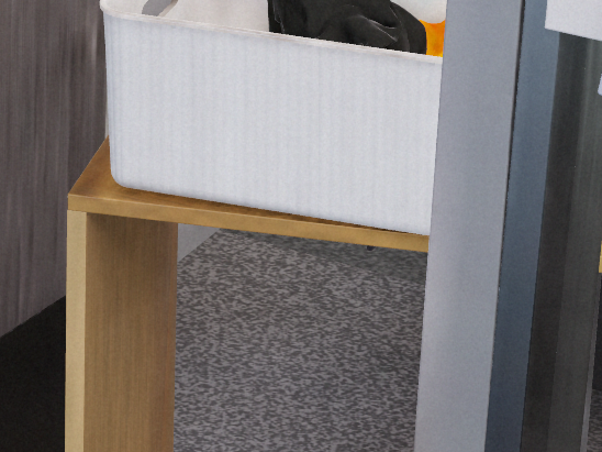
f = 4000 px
range point (539,182) to point (269,42) (metres) ... 0.7
point (200,90) depth from viewpoint (metres) ... 3.2
camera proximity point (48,14) vs point (508,395) ... point (508,395)
point (539,182) distance to camera (metres) ... 2.5
point (168,198) range from camera (metres) ... 3.3
